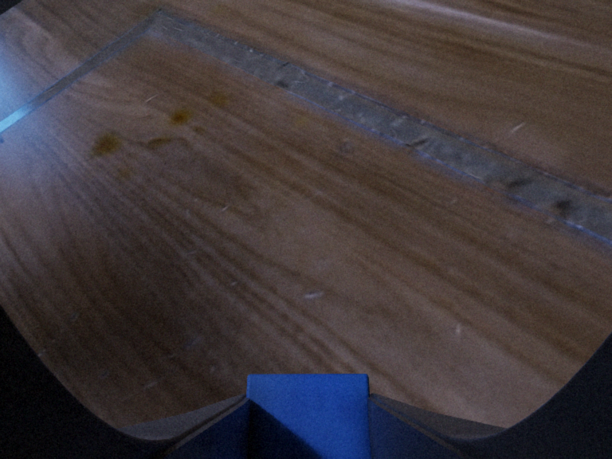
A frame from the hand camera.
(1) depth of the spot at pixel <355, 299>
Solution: 256 mm
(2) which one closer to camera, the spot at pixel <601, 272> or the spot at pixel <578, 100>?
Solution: The spot at pixel <601, 272>
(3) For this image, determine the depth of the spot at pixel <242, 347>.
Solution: 258 mm
